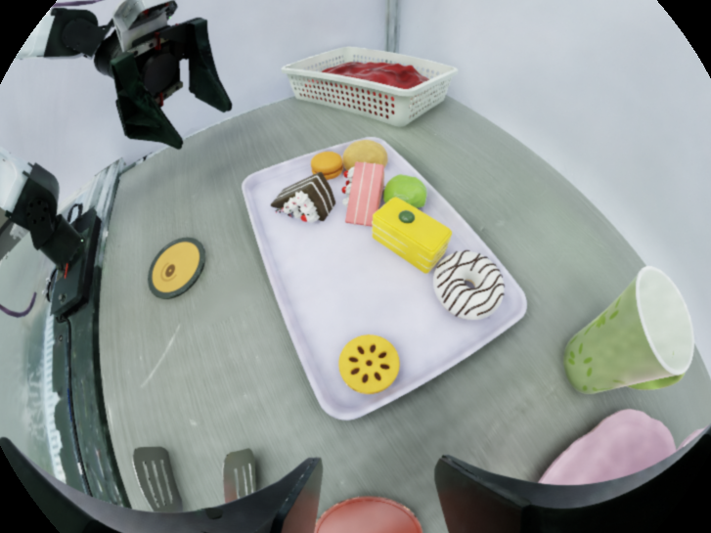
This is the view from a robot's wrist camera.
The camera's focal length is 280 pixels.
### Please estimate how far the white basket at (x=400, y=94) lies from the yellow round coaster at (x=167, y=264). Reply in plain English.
Just about 38.5 cm.

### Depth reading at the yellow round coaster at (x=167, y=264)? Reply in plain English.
The depth is 27.0 cm.

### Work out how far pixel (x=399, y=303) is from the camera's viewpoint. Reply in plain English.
Its depth is about 24.0 cm.

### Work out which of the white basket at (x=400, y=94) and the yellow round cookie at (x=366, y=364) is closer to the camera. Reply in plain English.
Going with the yellow round cookie.

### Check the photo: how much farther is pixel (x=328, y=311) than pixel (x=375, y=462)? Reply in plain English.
Pixel (x=328, y=311) is farther by 6.7 cm.

